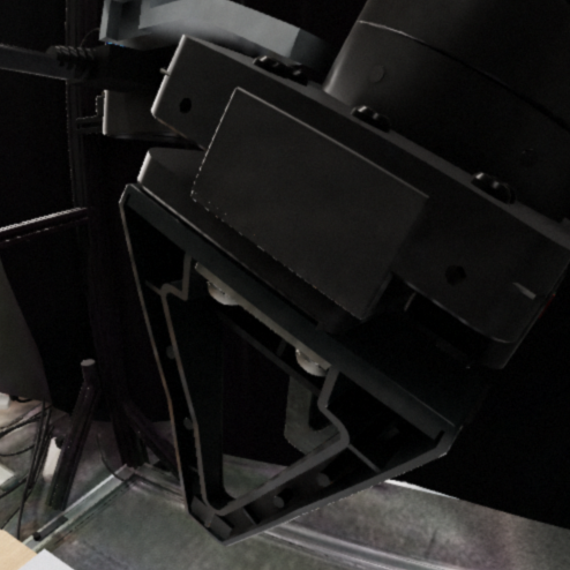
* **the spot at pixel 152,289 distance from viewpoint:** 9.7 cm.
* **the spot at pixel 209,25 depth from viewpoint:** 11.4 cm.
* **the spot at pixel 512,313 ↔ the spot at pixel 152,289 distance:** 6.5 cm.
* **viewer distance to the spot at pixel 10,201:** 117.3 cm.
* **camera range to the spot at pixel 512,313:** 5.5 cm.
